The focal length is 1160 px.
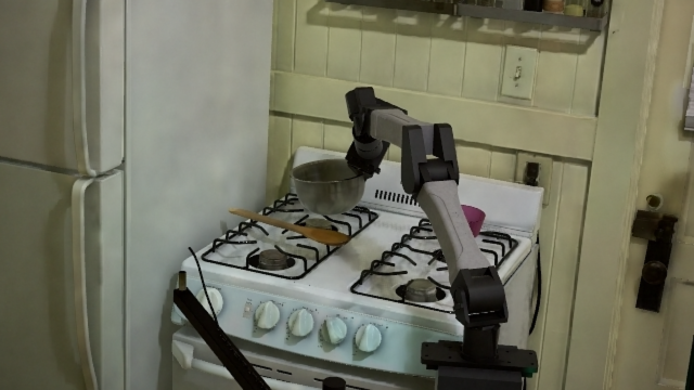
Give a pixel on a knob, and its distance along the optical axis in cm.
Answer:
[269,319], 225.9 cm

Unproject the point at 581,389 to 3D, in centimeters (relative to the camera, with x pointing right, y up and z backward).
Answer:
(55.6, -46.1, -274.7)

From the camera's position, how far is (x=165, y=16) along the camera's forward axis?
7.306ft

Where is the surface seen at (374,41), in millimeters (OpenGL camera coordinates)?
(64, 356, -2692)

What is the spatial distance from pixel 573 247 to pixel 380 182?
470mm

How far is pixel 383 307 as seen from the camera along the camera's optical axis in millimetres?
2207

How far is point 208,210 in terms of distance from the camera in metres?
2.547

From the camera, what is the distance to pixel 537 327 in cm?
276.1

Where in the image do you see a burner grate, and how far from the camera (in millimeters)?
(244,234), 2450 millimeters

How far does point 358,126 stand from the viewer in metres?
2.334

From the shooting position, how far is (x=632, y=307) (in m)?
2.779

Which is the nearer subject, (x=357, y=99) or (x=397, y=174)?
(x=357, y=99)

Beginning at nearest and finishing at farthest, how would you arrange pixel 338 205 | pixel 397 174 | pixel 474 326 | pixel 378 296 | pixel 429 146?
pixel 474 326
pixel 429 146
pixel 378 296
pixel 338 205
pixel 397 174

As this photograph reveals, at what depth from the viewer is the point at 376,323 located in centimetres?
220.6

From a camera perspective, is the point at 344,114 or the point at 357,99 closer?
the point at 357,99

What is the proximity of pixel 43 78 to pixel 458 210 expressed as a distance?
2.563ft

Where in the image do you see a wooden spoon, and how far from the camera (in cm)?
[326, 234], 245.8 cm

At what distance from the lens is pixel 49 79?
6.847 feet

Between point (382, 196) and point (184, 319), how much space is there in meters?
0.607

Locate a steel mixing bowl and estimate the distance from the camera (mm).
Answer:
(315, 183), 2499 mm

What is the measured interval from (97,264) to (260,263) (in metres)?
0.395
